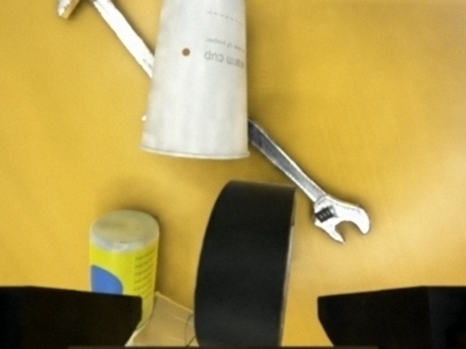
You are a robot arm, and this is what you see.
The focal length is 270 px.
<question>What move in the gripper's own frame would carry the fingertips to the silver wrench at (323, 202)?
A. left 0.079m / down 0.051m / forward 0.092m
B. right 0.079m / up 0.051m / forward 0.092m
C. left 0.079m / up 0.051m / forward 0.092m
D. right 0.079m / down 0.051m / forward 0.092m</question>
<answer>B.</answer>
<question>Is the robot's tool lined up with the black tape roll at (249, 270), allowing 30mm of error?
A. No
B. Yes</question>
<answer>B.</answer>
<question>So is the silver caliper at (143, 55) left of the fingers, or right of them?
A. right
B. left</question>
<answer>B.</answer>
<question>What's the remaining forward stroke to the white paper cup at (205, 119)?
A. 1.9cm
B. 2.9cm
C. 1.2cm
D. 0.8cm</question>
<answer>B.</answer>
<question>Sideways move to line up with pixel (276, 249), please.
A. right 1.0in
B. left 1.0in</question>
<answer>A.</answer>
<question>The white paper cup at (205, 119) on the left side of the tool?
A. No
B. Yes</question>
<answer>B.</answer>
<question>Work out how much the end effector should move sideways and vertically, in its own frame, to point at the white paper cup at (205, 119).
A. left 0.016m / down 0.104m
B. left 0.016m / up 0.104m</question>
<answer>B.</answer>
